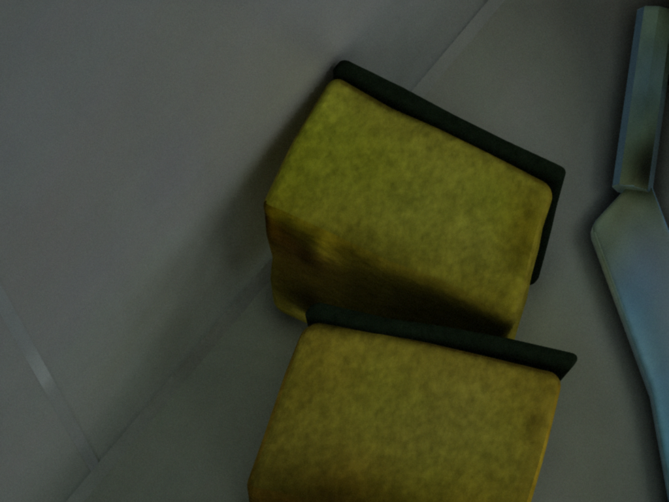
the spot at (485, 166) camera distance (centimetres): 57
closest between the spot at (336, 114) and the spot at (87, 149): spot at (87, 149)
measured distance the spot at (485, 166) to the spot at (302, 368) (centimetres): 7
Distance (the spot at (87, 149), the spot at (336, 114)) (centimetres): 12
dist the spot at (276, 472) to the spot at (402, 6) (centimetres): 14
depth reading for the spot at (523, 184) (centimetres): 57
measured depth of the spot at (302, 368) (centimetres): 55
